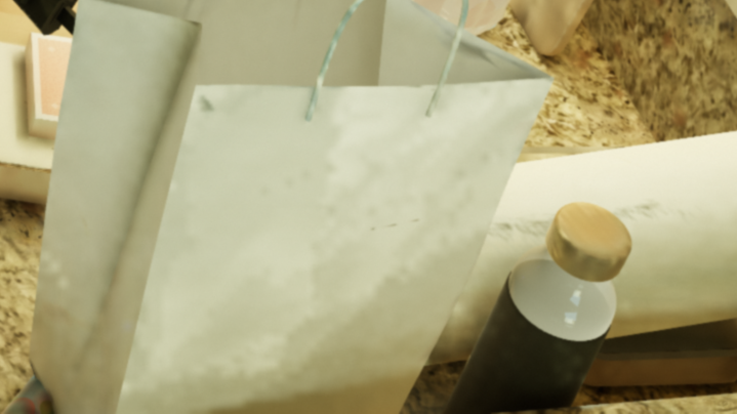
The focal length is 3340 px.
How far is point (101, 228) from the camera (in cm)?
206.7
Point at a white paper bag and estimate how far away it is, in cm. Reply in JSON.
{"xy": [200, 149], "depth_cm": 192.7}
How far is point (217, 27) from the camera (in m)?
2.016
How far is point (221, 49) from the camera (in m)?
2.034
